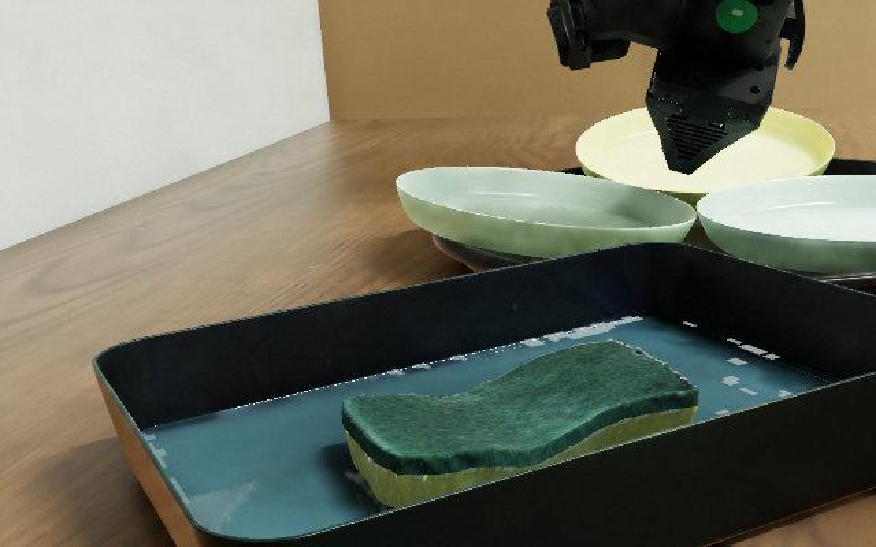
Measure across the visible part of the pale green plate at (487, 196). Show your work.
Physical size ≈ 16.7 cm
Edge pixels: (399, 196), (688, 232)
Size in pixels = sqrt((688 - 399)^2 + (232 - 196)^2) = 291 px
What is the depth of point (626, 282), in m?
0.506
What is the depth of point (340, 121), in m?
1.432
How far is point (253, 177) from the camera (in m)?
1.036
